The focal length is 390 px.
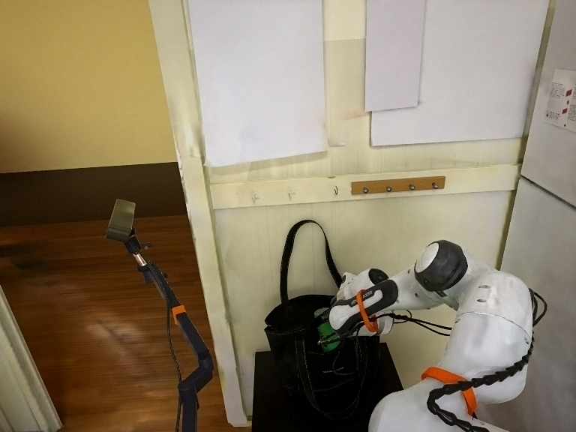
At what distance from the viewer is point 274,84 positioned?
118.2 centimetres

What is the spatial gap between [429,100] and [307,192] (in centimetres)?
48.9

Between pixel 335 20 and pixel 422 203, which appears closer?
pixel 335 20

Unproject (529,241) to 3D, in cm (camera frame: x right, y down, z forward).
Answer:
(78.9, 8.2, 128.4)

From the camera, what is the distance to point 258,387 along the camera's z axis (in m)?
1.478

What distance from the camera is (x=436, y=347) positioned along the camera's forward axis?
5.611 feet

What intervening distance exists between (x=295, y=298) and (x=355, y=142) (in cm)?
59.8

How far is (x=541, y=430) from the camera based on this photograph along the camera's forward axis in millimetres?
1280

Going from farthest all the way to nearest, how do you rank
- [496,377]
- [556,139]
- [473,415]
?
[473,415], [556,139], [496,377]

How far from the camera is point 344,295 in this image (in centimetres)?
116.7

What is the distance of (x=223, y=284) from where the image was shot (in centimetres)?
149.9

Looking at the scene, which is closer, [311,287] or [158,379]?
[311,287]

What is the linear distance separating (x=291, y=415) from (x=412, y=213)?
833mm

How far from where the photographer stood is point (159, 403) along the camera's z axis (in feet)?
6.449

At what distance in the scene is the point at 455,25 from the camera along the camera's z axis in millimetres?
1160

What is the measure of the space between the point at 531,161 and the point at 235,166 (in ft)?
3.127

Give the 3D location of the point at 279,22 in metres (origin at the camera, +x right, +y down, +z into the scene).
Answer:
(-0.025, -0.558, 1.130)
